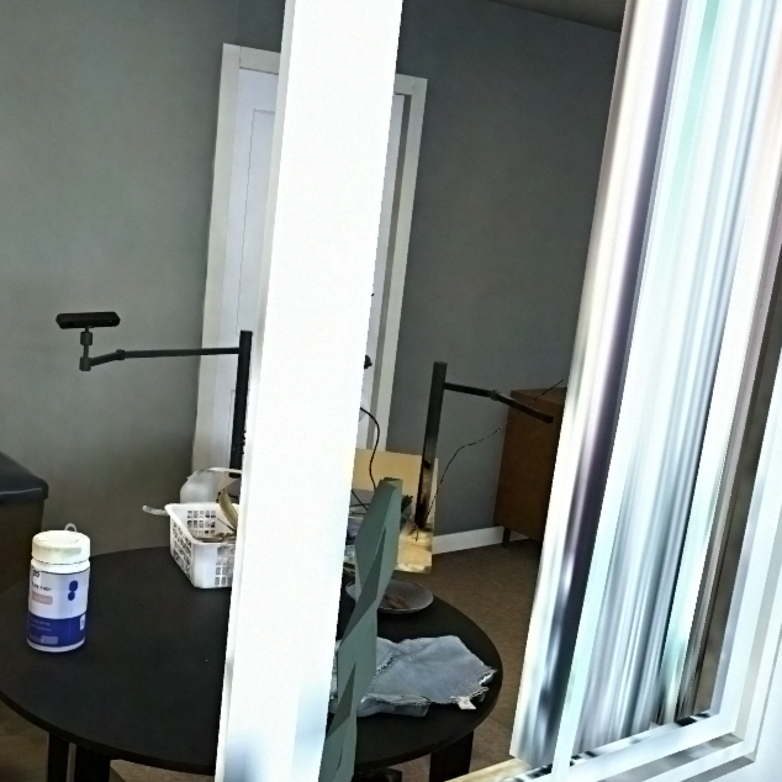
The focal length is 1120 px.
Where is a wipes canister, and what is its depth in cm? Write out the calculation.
Pixel: (62, 608)
Opposite edges: (55, 652), (60, 564)
Span in the image = sqrt((60 - 55)^2 + (652 - 564)^2) = 88 px
Physical span ≈ 17.5 cm
Depth = focal length * physical span / span in the image = 1120 * 17.5 / 88 = 222.7 cm
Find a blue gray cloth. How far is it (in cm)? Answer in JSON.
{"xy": [408, 680], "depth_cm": 215.4}
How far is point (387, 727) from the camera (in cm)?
199.1
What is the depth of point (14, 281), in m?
3.723
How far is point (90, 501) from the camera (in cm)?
410.8
